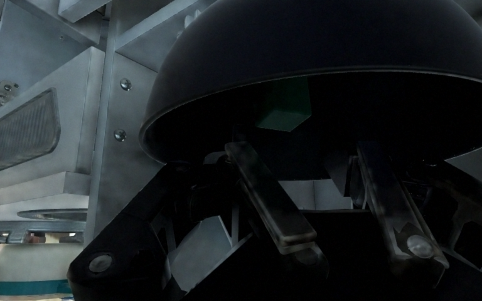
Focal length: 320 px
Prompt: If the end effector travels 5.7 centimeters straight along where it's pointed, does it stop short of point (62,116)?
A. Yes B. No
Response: B

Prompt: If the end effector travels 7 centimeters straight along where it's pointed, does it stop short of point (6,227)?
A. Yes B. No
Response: A

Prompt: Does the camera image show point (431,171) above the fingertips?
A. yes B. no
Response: B

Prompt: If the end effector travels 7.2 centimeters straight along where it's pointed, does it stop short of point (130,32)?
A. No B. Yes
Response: A

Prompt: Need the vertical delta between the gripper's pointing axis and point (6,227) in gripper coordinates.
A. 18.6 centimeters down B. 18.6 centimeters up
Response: A

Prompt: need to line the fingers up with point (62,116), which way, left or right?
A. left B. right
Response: A

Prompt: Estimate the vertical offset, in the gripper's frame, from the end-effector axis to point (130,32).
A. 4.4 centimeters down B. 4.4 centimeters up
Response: B

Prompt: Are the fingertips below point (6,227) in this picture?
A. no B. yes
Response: A

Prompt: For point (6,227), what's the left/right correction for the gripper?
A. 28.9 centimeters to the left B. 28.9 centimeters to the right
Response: A

